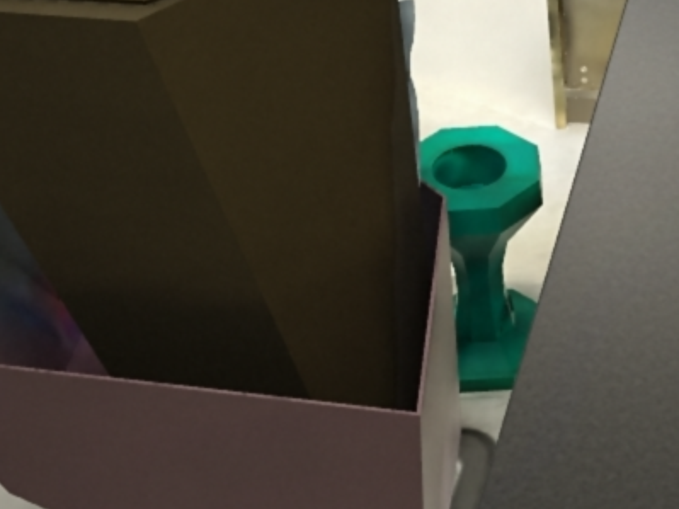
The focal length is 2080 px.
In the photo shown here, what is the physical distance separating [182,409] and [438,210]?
294mm

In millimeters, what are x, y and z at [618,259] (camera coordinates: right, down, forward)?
(129, 3, 959)

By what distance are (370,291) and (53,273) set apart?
0.816 feet

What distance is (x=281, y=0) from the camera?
1.559m

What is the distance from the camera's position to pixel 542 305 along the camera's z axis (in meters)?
0.940

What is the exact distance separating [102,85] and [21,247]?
0.335 metres

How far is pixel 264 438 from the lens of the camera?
1.603 m

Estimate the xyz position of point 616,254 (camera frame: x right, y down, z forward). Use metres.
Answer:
(0.128, 0.000, 0.962)

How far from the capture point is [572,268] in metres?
0.958

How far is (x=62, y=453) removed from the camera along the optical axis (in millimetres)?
1684

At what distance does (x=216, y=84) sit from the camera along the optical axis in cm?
154.9

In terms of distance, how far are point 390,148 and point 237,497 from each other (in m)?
0.298

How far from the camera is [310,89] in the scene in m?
1.595

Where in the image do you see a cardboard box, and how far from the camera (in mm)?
(201, 99), 1545 mm

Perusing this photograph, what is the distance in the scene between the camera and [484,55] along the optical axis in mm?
2385
